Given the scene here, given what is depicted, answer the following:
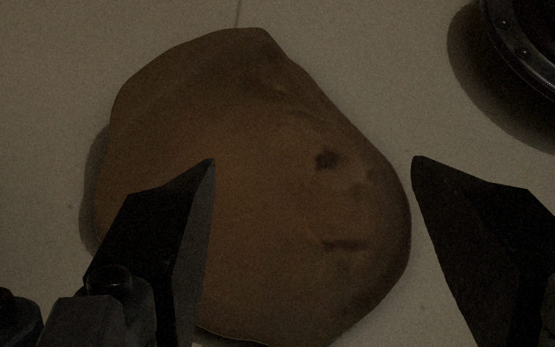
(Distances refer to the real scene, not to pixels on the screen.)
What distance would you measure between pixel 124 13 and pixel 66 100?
3.90 inches

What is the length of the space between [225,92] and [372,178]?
0.395 ft

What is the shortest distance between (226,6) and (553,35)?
0.903 feet

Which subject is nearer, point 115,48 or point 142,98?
point 142,98

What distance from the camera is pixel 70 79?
406mm

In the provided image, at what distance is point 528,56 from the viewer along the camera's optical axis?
0.45m

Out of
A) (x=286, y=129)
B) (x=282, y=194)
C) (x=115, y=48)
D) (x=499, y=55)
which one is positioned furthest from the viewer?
(x=499, y=55)

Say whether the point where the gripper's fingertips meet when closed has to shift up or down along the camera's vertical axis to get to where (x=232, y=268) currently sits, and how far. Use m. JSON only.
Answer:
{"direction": "down", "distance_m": 0.059}

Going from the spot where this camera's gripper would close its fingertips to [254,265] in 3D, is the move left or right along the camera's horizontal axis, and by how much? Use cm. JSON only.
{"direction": "left", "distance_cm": 2.3}

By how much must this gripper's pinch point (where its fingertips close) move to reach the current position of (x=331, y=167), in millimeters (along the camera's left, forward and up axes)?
(-29, 253, 3)

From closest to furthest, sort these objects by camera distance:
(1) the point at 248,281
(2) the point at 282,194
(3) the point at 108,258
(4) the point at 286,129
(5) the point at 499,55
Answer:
1. (3) the point at 108,258
2. (1) the point at 248,281
3. (2) the point at 282,194
4. (4) the point at 286,129
5. (5) the point at 499,55

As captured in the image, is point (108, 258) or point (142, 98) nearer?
point (108, 258)

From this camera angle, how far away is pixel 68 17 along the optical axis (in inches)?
17.14

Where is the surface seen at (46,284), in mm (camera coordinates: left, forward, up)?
(137, 328, -66)

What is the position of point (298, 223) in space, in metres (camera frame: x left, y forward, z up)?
(-0.013, 0.357, -0.033)

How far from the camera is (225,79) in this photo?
390 mm

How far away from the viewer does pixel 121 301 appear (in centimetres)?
6.7

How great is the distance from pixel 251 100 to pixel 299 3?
146 mm

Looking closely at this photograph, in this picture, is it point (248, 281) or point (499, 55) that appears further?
point (499, 55)

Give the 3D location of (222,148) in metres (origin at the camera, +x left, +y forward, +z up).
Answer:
(0.037, 0.375, 0.017)

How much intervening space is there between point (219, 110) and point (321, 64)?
4.80 inches

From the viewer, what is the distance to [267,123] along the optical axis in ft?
1.29

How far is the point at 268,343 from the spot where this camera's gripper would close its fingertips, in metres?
0.21

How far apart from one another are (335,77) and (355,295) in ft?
0.65

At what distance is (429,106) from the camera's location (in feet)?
1.53

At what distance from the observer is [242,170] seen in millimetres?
369

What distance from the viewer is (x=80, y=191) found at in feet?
1.19
